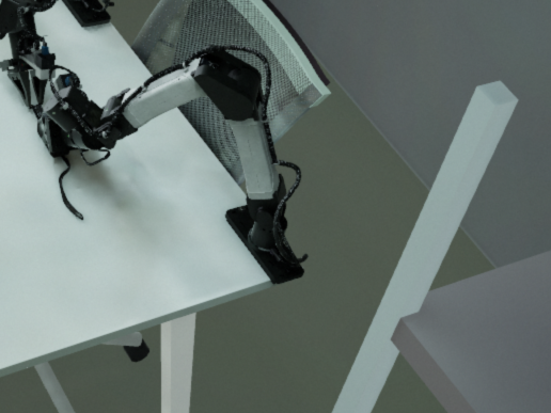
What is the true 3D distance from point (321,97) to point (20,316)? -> 76 cm
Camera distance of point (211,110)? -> 333 cm
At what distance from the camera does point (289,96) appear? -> 319 cm
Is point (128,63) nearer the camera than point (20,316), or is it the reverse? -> Point (20,316)
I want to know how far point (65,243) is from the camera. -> 298 cm
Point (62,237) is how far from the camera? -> 299 cm
